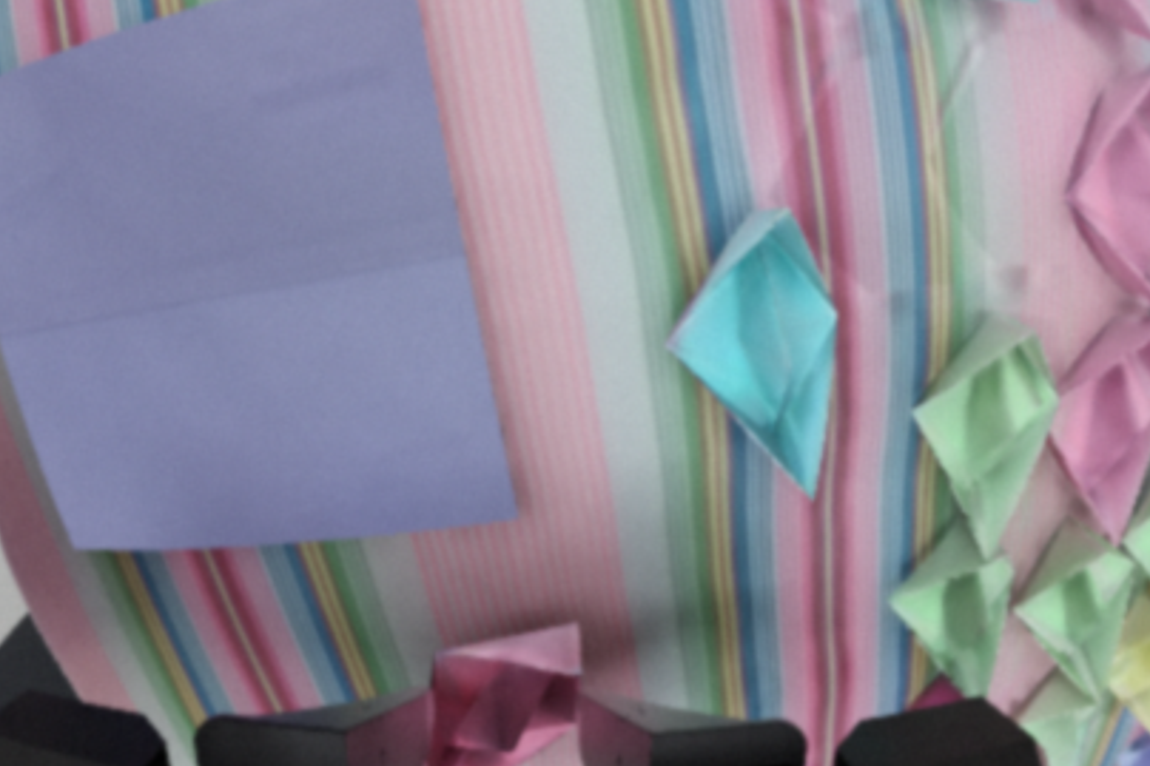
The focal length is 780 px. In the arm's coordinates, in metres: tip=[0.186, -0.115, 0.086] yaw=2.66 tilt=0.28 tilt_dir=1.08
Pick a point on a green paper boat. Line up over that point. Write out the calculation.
Green paper boat: pixel (957, 625)
Spot straight below the gripper: (507, 641)
Error right in the image ≈ 0.142 m
Error up in the image ≈ -0.005 m (as if seen from straight overhead; perspective puts the point's pixel above the landing spot)
Image right, in the arm's axes = (cos(yaw), sin(yaw)) = (cos(2.66), sin(2.66)) = (-0.886, 0.463)
Image up, in the arm's axes = (-sin(yaw), cos(yaw)) = (-0.463, -0.886)
Move = error right · image right + error up · image up = 0.142 · (-0.886, 0.463) + (-0.005) · (-0.463, -0.886) = (-0.123, 0.070) m
Target = tip + move = (0.186, -0.115) + (-0.123, 0.070) = (0.063, -0.045) m
Distance to move = √((-0.123)² + 0.070²) = 0.142 m
Already lined up (within 0.02 m)? 0.142 ≥ 0.02, so no
